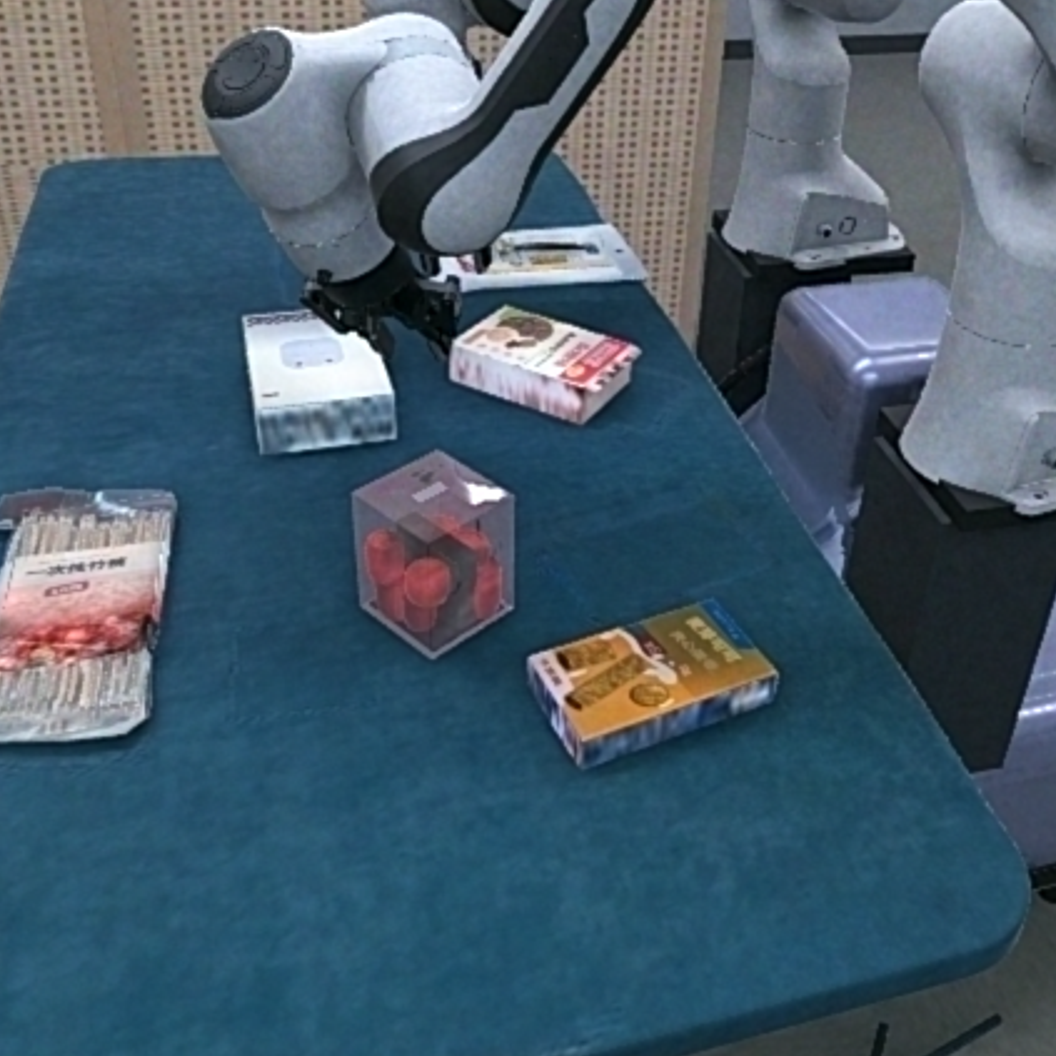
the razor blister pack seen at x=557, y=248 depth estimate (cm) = 145.5
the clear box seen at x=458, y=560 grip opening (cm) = 11.4
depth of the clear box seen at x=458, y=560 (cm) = 84.6
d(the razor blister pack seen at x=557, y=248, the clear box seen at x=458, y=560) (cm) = 68.4
